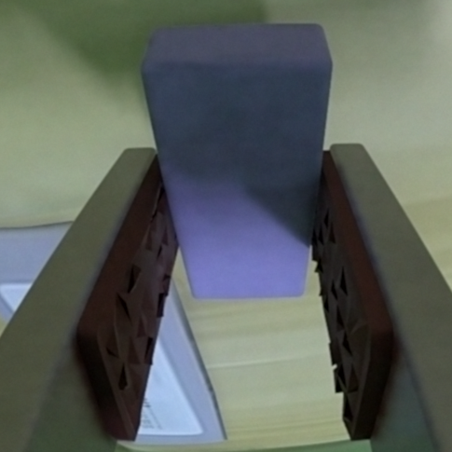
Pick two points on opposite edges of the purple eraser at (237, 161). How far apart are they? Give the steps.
Actual size ≈ 2.0 cm
Edge pixels: (159, 161), (321, 161)
Size in the image = 321 - 159 = 162 px
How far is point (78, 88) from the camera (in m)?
0.112
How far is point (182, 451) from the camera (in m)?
0.327
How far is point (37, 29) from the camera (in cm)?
10.0
